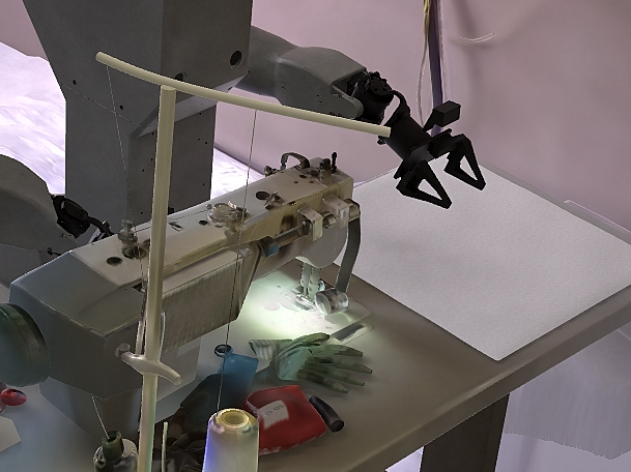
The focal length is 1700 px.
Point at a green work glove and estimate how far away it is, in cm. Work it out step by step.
Pixel: (309, 363)
Endpoints: (247, 343), (371, 372)
Apparent size = sqrt((371 - 247)**2 + (372 - 343)**2) = 127 px
Real size ~ 18.6 cm
Depth = focal length * real size / apparent size = 1700 * 18.6 / 127 = 249.0 cm
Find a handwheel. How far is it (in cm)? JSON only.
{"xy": [18, 333], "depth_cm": 210.7}
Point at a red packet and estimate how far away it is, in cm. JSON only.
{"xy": [300, 419], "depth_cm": 228.3}
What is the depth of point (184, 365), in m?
2.357
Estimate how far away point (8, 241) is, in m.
2.371
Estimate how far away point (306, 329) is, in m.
2.527
